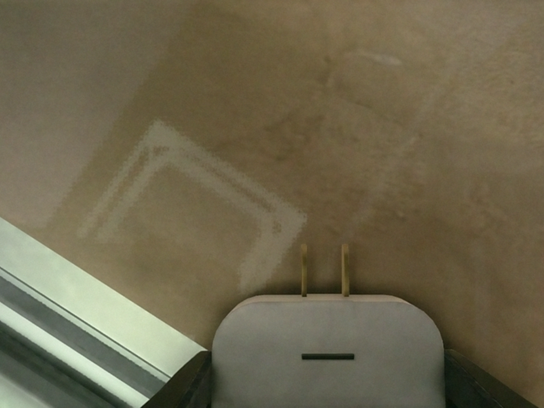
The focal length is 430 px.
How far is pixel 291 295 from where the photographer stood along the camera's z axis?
13.5cm

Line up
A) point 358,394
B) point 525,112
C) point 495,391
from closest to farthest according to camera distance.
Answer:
point 495,391, point 358,394, point 525,112

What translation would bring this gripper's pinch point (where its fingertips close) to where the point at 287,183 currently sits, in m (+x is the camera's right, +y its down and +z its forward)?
(-0.011, -0.056, 0.012)

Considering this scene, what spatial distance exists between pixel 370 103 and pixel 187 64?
0.063 m

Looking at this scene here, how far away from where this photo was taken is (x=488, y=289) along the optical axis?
135 millimetres

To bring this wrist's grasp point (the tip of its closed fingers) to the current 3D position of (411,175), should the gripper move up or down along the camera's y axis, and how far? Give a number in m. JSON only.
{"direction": "up", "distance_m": 0.058}

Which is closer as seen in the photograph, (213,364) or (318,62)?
(213,364)

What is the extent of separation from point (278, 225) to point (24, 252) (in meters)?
0.095

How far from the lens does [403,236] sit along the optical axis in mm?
138

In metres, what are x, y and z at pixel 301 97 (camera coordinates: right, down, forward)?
(0.010, -0.035, 0.144)

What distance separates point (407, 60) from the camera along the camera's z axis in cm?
14.3

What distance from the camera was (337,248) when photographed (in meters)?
0.139

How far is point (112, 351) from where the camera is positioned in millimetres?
166

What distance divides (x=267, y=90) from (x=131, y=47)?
4.8 cm

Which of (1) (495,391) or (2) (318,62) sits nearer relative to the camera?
(1) (495,391)

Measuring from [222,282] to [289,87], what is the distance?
0.068m

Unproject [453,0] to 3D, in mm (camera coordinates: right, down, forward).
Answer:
(62, -70, 144)

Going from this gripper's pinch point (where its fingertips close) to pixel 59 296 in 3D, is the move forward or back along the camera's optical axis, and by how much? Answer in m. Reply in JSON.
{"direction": "forward", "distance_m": 0.031}

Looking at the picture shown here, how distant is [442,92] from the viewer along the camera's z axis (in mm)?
142

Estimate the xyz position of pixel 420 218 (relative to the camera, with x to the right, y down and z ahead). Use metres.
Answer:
(0.048, 0.005, 0.138)

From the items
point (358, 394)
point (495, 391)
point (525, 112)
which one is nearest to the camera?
point (495, 391)

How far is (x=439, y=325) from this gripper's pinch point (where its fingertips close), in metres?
0.039

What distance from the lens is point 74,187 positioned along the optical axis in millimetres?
145

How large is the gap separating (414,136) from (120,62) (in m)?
0.101

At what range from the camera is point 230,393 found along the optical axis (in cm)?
12.0

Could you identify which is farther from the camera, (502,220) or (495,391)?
(502,220)

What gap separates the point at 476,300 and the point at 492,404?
0.157ft
